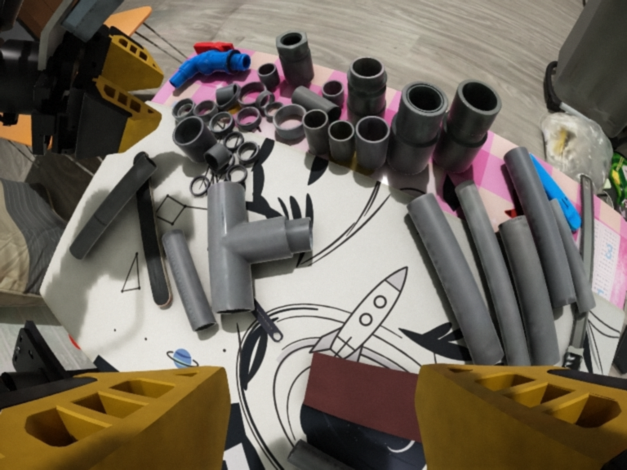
Question: How far apart are the dark grey pipe fitting @ (x=420, y=130) and the reddish-brown sheet @ (x=346, y=386) in real space, point to point?
Answer: roughly 19.7 centimetres

Question: Distance of the surface at (x=242, y=240) relative to the long grey pipe @ (x=511, y=323)?
Answer: I'd say 21.7 centimetres.

Question: So how much further back is the dark grey pipe fitting @ (x=420, y=130) than the surface at (x=84, y=121), then?
Answer: Around 5.2 centimetres, I think.

Question: Taking depth into account, what's the distance between the surface at (x=7, y=96) and the surface at (x=322, y=414)?
Answer: approx 33.4 centimetres

Question: Tell me how far into the scene the long grey pipe @ (x=511, y=323) sits, measured from the camera.
Answer: It's about 19.1 centimetres away.

